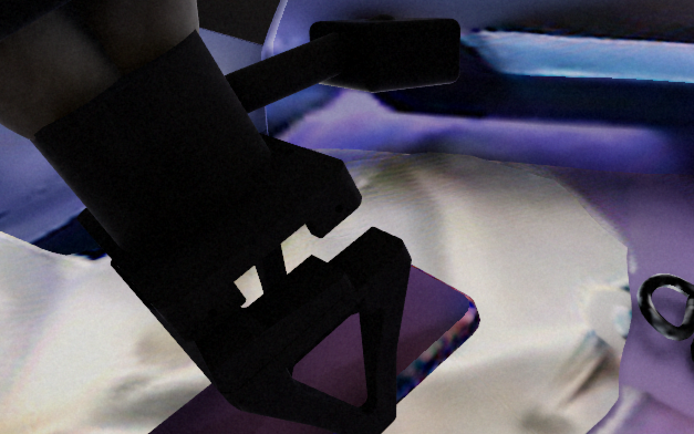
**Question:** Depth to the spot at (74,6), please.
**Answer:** The spot at (74,6) sits about 17.0 cm away.

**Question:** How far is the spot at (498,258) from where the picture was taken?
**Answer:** Looks like 48.9 cm.

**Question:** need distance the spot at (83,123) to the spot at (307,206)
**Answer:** They're about 6.1 cm apart.

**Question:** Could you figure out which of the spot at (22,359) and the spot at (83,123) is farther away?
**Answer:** I think the spot at (22,359).

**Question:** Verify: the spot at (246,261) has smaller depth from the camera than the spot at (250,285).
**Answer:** Yes

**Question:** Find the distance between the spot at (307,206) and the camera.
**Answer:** 17.9 cm.

